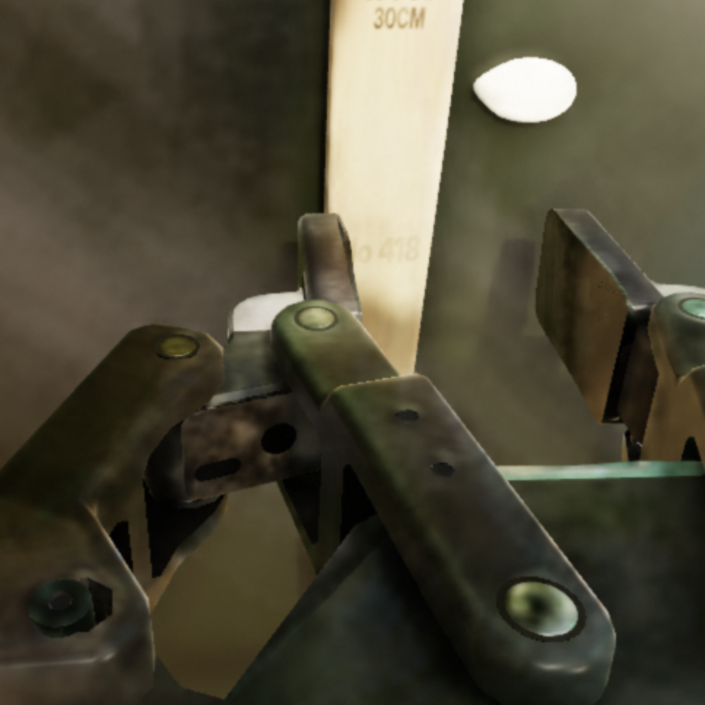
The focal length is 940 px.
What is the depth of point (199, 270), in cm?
18.6
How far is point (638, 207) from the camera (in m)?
0.187
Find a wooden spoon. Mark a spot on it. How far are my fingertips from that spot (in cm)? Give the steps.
Where the fingertips would meet: pixel (437, 259), depth ~ 17.2 cm
Wooden spoon: pixel (380, 5), depth ~ 15.5 cm
Ahead = object depth - fingertip depth = 15.5 - 17.2 = -1.7 cm
Right of the fingertips ~ -1.2 cm
Down from the fingertips ~ -4.1 cm
Distance = sqrt(ahead**2 + right**2 + down**2) = sqrt((-1.7)**2 + (-1.2)**2 + (-4.1)**2) = 4.6 cm
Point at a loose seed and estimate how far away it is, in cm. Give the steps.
Pixel: (510, 97)
Edges: (474, 90), (576, 90)
Size in the image = 576 - 474 = 102 px
Real size ~ 1.9 cm
Depth = focal length * real size / size in the image = 940 * 1.9 / 102 = 17.5 cm
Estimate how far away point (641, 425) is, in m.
0.134
